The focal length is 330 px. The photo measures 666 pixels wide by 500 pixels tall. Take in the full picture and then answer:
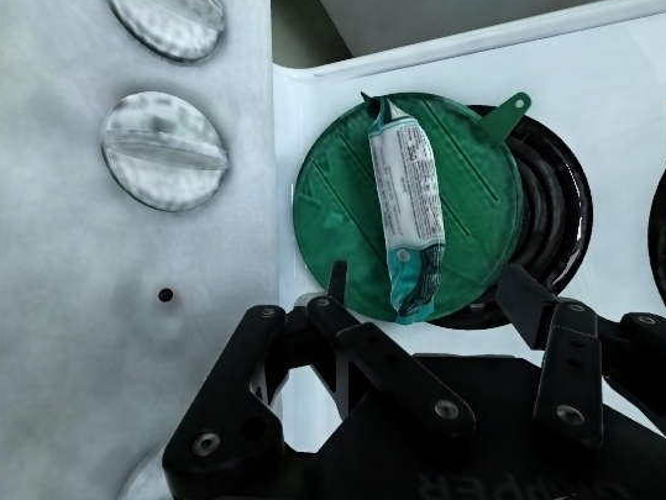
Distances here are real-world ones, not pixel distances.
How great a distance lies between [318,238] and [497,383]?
23.8cm

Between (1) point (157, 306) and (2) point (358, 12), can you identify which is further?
(2) point (358, 12)

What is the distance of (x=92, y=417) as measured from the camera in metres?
0.13

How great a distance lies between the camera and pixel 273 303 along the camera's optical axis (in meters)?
0.20

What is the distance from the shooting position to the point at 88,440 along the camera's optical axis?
13.2cm

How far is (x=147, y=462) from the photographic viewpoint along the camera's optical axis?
5.60 inches

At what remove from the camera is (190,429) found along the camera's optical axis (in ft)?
0.24

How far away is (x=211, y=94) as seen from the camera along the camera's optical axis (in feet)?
0.57

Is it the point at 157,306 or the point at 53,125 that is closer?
the point at 53,125

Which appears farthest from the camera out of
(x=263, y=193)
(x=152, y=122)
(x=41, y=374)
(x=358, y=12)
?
(x=358, y=12)

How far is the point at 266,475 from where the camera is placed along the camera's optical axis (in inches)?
2.78

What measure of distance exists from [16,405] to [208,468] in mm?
98

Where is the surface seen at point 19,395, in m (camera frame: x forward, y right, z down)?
(0.117, -0.106, 0.049)

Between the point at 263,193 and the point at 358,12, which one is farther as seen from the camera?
the point at 358,12

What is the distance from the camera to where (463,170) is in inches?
10.30

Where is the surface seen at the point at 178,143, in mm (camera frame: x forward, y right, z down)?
(137, -63, -44)

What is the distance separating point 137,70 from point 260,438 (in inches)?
6.16

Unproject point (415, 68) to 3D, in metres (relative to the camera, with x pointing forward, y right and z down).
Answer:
(0.291, 0.075, -0.163)

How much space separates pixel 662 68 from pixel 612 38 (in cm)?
4.1

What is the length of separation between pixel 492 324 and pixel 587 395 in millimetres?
214

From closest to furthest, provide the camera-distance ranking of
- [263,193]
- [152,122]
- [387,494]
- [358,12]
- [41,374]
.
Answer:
[387,494]
[41,374]
[152,122]
[263,193]
[358,12]

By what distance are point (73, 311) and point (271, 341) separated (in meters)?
0.08

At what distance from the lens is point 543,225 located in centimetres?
24.9
